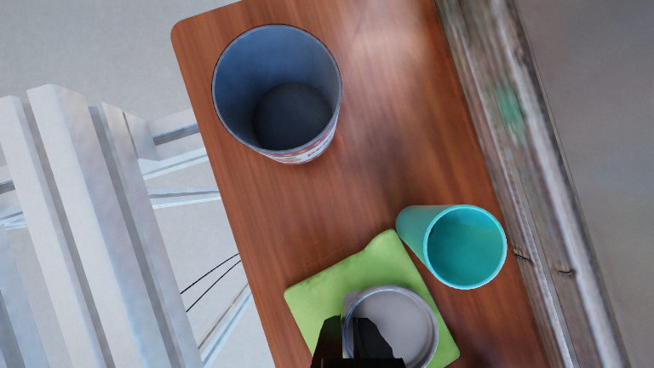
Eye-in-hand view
Give me the depth of the turquoise cup at column 456, row 251. Tell me briefly.
The turquoise cup at column 456, row 251 lies at roughly 0.118 m from the camera.
Give me the depth of the spot at pixel column 264, row 315. Tell me briefly.
The spot at pixel column 264, row 315 lies at roughly 0.145 m from the camera.
Give me the depth of the spot at pixel column 627, row 297. Tell me briefly.
The spot at pixel column 627, row 297 lies at roughly 0.098 m from the camera.
Give me the depth of the spot at pixel column 422, row 277. Tell me briefly.
The spot at pixel column 422, row 277 lies at roughly 0.147 m from the camera.
Give me the depth of the spot at pixel column 572, row 168. Tell me briefly.
The spot at pixel column 572, row 168 lies at roughly 0.103 m from the camera.
Give me the depth of the spot at pixel column 322, row 81. Tell me briefly.
The spot at pixel column 322, row 81 lies at roughly 0.125 m from the camera.
